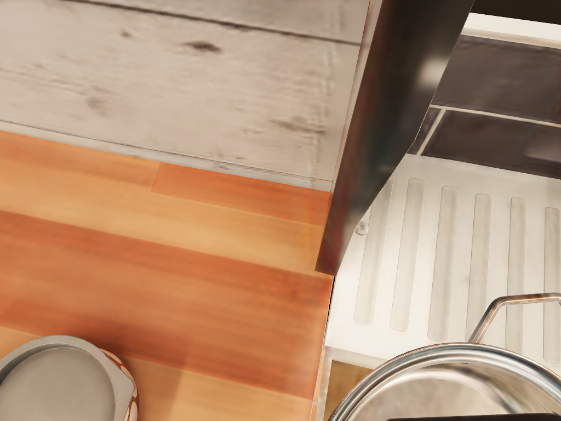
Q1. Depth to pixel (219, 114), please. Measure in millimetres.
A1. About 202 mm.

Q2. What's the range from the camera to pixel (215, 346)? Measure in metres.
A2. 0.227 m.

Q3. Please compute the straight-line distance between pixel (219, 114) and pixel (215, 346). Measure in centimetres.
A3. Just about 11.4 cm.

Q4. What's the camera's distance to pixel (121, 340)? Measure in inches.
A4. Somewhere near 9.0 in.

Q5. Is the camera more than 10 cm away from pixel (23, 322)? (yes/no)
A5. Yes

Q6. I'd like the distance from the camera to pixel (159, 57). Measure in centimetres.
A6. It's roughly 17.2 cm from the lens.

